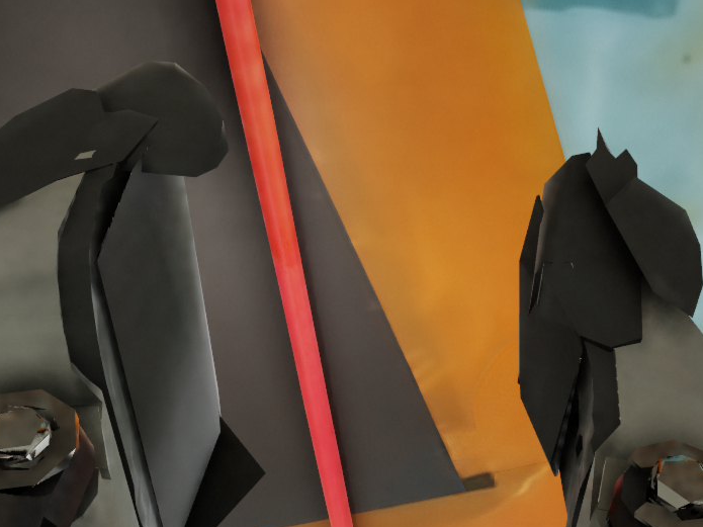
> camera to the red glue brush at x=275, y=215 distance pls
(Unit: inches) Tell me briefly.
The red glue brush at x=275, y=215 sits about 9.1 inches away.
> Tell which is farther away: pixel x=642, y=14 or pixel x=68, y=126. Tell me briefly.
Pixel x=642, y=14, by depth.
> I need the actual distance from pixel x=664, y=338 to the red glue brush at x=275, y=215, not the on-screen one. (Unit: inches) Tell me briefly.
Just about 5.3 inches.
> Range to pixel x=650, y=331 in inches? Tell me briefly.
About 4.1 inches.
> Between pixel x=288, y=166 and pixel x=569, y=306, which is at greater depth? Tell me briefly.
Pixel x=288, y=166, I'd say.
